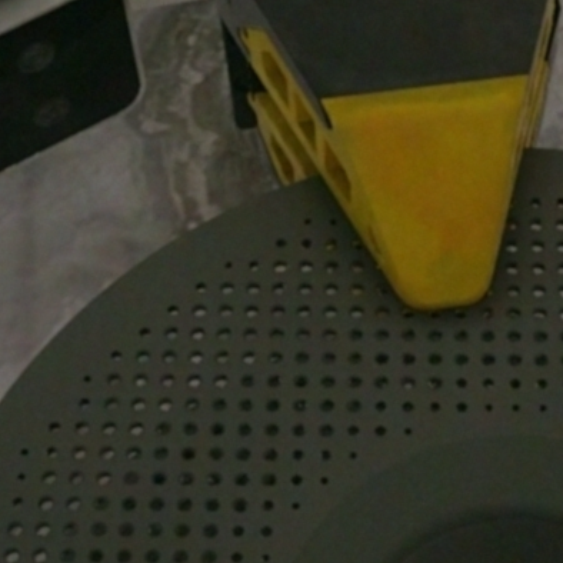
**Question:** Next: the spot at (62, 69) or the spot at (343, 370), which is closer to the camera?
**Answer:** spot at (343, 370)

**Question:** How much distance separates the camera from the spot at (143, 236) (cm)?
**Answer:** 39.7

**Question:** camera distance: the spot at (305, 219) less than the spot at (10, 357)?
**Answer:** yep

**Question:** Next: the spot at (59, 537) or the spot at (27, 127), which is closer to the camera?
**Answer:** spot at (59, 537)

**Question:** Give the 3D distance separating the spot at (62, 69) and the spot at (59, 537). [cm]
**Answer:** 10.2

